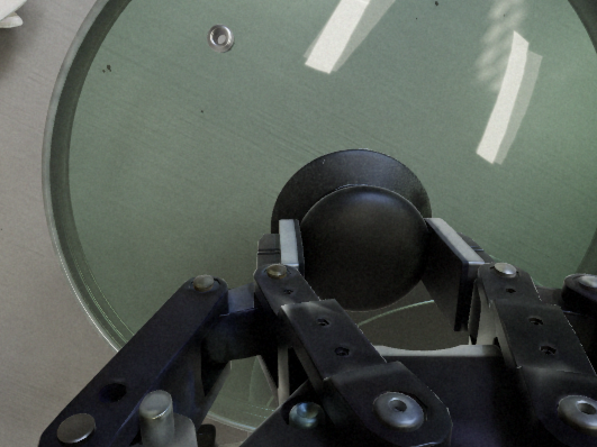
the spot at (320,412) or the spot at (559,302) nearer to camera
the spot at (320,412)
Is the separation between the spot at (340,291) and the camera under 0.4 m? True or false?
true
Does the camera see the spot at (536,423) from a shorter distance than the spot at (360,179)? True or false?
true
Checking: how far is the spot at (444,295) from my camera right now?
around 0.146 m
What's the depth to the spot at (563,349)?
around 0.089 m
